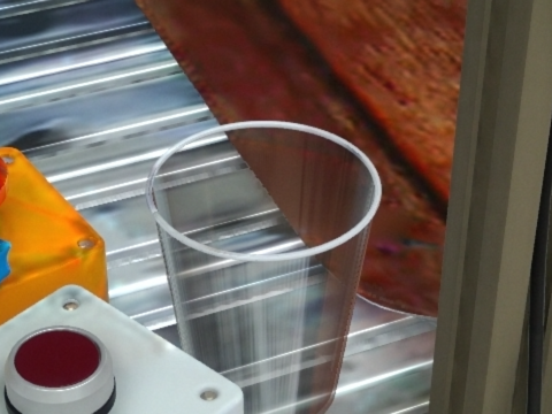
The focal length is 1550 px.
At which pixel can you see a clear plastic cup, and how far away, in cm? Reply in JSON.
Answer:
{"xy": [275, 260], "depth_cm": 45.2}

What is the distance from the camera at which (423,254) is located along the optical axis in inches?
23.12

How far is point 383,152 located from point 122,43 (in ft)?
0.481

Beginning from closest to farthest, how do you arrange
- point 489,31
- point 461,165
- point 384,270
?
1. point 489,31
2. point 461,165
3. point 384,270

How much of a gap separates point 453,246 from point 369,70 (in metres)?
0.261

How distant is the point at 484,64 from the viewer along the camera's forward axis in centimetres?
40.7

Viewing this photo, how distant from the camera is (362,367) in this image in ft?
1.771

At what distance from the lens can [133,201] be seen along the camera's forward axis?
617 millimetres

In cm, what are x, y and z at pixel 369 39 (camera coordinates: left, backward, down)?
(-4.4, -71.9, -7.8)

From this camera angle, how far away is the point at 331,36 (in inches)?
28.39

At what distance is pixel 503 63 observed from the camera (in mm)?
396

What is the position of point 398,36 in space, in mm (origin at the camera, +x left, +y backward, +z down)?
(-57, -721, -80)

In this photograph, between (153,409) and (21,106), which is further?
(21,106)

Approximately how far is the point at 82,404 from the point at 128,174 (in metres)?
0.229

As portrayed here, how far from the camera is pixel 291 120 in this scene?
26.11 inches

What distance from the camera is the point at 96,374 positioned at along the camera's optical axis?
41.5 centimetres

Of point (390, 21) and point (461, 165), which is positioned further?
point (390, 21)

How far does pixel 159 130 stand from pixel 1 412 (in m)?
0.266
